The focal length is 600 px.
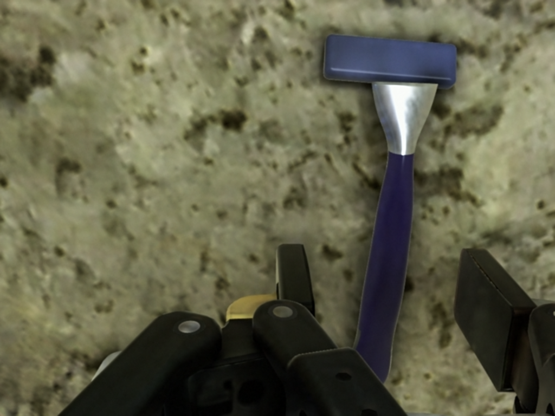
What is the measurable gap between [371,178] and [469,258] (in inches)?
1.93

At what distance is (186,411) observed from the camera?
11.4 centimetres

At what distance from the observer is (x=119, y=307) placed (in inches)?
8.27

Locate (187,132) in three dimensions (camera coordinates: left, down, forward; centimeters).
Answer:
(2.9, -2.4, 19.0)

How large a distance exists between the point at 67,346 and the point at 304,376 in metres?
0.148

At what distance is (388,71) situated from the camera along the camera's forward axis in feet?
0.571

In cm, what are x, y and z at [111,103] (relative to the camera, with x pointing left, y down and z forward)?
(5.2, -3.3, 18.7)

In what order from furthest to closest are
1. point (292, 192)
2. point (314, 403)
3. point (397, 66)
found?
point (292, 192) → point (397, 66) → point (314, 403)

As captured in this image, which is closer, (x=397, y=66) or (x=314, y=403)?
(x=314, y=403)

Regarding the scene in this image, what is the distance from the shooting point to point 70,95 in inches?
7.33

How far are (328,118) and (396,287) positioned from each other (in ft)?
0.186

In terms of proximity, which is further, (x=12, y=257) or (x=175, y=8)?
(x=12, y=257)

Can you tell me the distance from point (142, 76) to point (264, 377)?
10.7cm

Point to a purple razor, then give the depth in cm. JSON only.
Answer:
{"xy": [414, 84], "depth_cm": 16.9}

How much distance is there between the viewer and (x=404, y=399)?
22.4 cm

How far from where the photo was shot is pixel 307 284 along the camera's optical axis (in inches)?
5.39

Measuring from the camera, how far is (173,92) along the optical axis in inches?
7.33

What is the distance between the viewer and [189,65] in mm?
184
